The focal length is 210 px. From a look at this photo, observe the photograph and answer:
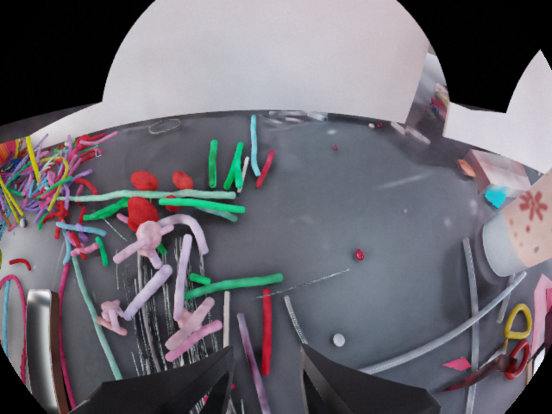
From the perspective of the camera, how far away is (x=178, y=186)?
182 millimetres

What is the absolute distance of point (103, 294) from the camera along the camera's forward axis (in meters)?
0.148

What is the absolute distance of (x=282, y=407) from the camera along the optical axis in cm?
11.1

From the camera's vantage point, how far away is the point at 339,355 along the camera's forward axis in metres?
0.133

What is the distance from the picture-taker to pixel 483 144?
18.9 cm

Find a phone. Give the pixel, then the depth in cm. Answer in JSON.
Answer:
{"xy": [53, 297], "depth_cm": 12.4}

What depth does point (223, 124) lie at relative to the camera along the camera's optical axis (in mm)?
260

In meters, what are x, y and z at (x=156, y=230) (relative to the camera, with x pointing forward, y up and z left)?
(0.145, -0.018, 0.092)

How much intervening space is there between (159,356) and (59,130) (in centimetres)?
44.2

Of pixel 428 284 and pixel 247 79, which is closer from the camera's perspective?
pixel 428 284

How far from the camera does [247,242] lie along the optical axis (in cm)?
18.1

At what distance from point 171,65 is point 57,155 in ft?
0.868

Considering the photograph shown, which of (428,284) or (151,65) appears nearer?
(428,284)

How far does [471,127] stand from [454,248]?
161mm

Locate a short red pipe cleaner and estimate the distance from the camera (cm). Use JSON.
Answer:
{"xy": [268, 341], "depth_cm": 13.6}

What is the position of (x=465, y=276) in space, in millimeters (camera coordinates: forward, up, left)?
(157, -76, -206)

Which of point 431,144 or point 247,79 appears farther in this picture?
point 431,144

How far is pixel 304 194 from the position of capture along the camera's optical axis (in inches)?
8.10

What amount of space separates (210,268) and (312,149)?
0.550ft
